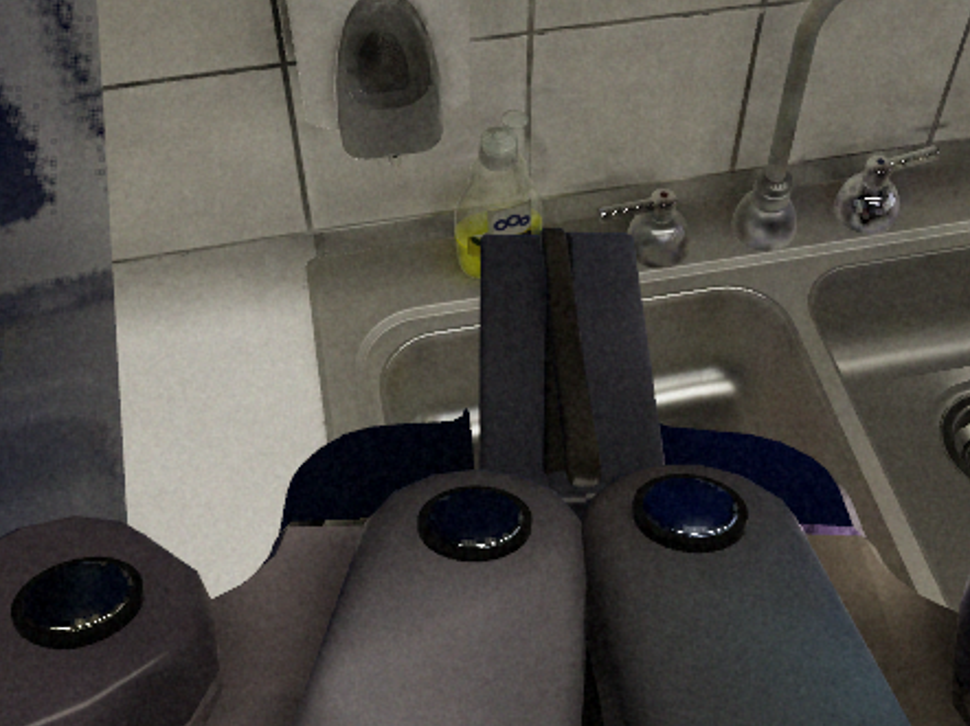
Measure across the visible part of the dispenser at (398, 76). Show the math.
Physical size: about 7.5 cm
Opposite edges: (335, 76), (440, 76)
Size in the image = 440 - 335 = 105 px
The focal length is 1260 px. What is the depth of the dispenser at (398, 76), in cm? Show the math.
Distance = focal length * physical size / size in the image = 1260 * 7.5 / 105 = 90.0 cm
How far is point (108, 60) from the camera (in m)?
0.967
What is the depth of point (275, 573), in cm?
6.8
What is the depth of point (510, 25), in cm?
102.5
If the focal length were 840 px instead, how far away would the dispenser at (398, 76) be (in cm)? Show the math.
Distance = focal length * physical size / size in the image = 840 * 7.5 / 105 = 60.0 cm
